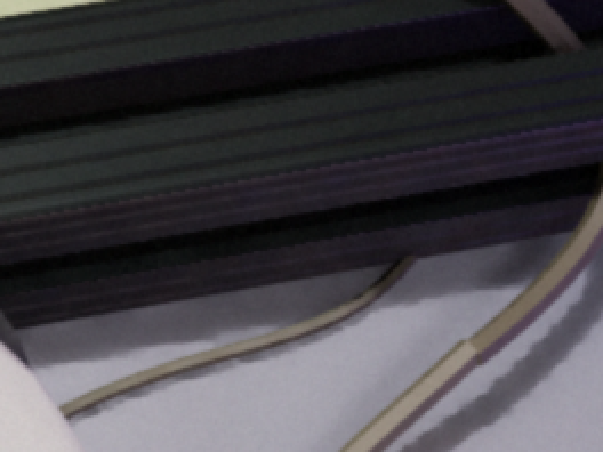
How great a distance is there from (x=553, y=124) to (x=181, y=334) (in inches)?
1.78

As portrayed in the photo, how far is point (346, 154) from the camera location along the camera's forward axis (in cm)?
48.1

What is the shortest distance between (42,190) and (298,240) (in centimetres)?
3.2

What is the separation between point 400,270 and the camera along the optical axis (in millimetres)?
501

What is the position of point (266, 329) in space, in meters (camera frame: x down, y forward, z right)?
(0.011, 0.497, -0.004)

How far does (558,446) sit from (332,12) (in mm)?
51

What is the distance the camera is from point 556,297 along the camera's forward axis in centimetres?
49.2

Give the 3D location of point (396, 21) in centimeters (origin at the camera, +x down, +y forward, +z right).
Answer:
(-2.1, 49.0, 1.0)

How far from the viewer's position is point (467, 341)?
48.6cm

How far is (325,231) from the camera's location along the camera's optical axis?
494 mm

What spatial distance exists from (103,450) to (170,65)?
4.0 cm

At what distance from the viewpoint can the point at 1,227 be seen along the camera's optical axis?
472 mm

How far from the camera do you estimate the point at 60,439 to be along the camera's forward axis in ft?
1.344

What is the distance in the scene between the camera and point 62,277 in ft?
1.596

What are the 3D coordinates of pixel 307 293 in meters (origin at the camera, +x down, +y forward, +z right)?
(0.007, 0.500, 0.001)

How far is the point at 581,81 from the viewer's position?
489 millimetres
